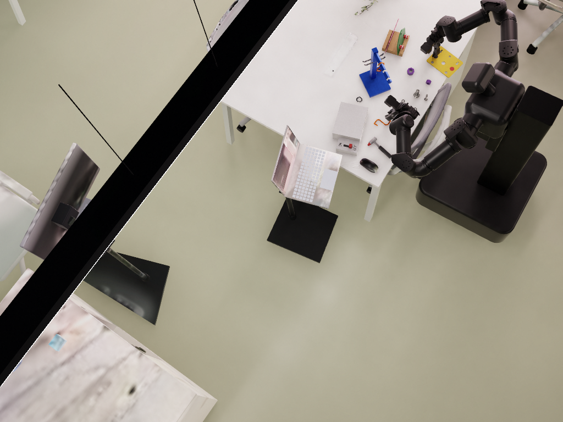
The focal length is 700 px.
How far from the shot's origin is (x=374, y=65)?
3876 millimetres

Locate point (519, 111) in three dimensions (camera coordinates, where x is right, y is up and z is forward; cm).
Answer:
(111.3, 46.3, 328.5)

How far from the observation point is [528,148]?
3538 mm

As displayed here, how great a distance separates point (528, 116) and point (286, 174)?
121.0 cm

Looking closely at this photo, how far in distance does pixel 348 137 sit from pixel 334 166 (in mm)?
236

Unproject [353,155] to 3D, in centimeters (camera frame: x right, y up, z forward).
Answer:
(40.3, 31.1, 391.7)

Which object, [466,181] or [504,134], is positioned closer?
[504,134]

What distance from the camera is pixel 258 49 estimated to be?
6.908 feet

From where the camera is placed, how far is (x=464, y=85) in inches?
132.96

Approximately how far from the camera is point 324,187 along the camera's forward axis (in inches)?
145.95

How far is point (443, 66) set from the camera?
4.031 metres

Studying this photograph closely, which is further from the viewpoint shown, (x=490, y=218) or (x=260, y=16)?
(x=490, y=218)

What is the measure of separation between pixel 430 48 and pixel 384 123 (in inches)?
18.70

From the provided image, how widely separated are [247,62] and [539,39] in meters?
3.288

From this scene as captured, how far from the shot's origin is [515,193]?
13.825 feet

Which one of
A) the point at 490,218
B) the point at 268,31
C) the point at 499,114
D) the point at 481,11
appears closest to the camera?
the point at 268,31

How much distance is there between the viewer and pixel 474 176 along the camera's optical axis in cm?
426.6
